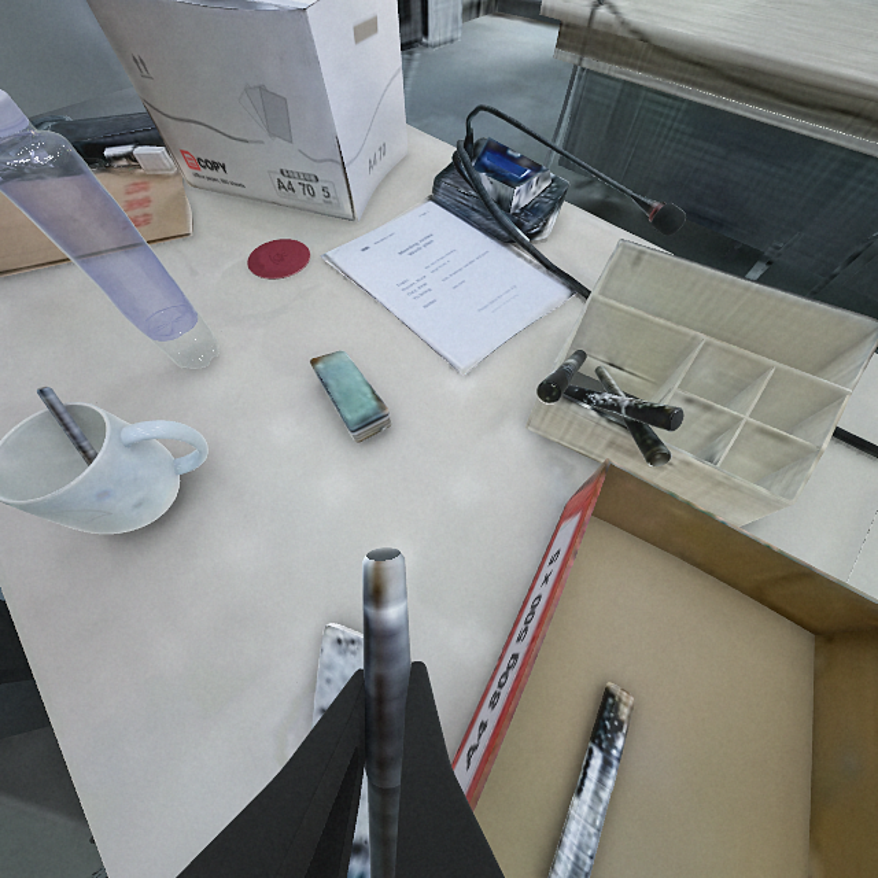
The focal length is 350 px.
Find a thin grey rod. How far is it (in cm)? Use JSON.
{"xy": [88, 458], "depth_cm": 28.6}
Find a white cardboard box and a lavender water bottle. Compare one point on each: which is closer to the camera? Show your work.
White cardboard box: at (314, 69), depth ~ 40.5 cm
Lavender water bottle: at (100, 232), depth ~ 27.7 cm
Depths: 27.7 < 40.5
Closer to the camera: lavender water bottle
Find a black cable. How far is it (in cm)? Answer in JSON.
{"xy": [478, 185], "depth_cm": 53.0}
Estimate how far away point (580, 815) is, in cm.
22.1
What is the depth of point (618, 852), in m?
0.226
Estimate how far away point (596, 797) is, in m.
0.224
